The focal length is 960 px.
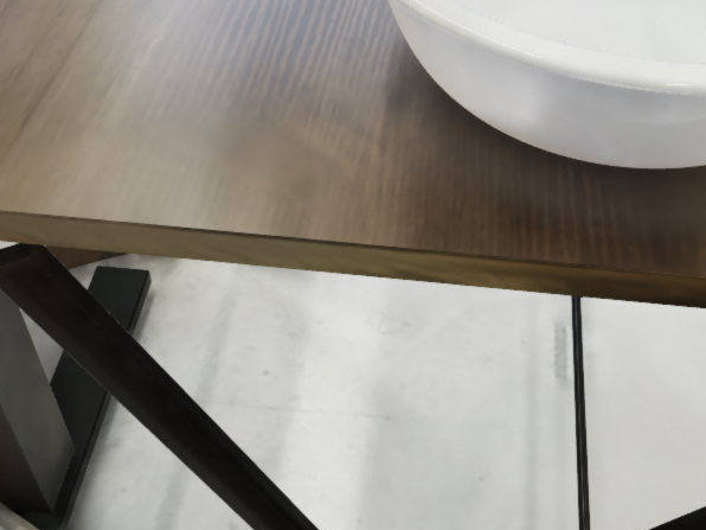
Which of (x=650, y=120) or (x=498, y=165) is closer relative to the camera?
(x=650, y=120)

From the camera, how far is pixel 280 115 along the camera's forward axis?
0.349 metres

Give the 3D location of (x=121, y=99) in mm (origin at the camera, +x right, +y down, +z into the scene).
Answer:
(-86, -61, 356)

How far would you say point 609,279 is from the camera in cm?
30.1

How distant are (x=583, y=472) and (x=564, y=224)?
70.9 cm

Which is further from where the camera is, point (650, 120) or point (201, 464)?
point (201, 464)

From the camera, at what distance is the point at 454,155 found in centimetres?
33.4

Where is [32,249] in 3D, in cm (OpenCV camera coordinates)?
(-11.2, -0.5, 33.3)

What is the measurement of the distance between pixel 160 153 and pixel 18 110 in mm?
60

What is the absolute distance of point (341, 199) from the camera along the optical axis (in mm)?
318

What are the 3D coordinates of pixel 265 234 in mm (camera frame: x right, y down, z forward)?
(-28, -10, 307)

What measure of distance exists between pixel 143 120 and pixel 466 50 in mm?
126

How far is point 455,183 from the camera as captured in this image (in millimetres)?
324

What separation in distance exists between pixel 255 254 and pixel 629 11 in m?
0.189

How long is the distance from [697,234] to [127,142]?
0.196 metres

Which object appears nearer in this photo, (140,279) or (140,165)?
(140,165)

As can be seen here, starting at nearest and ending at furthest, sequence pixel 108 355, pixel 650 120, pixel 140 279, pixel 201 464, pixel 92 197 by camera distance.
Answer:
1. pixel 650 120
2. pixel 92 197
3. pixel 108 355
4. pixel 201 464
5. pixel 140 279

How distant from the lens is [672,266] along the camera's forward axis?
0.978 ft

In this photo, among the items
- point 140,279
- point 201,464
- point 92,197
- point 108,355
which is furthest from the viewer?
point 140,279

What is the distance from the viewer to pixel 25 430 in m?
0.883

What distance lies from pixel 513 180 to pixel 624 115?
0.188 ft

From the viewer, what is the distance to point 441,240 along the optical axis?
306mm

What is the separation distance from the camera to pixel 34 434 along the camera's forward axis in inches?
35.66
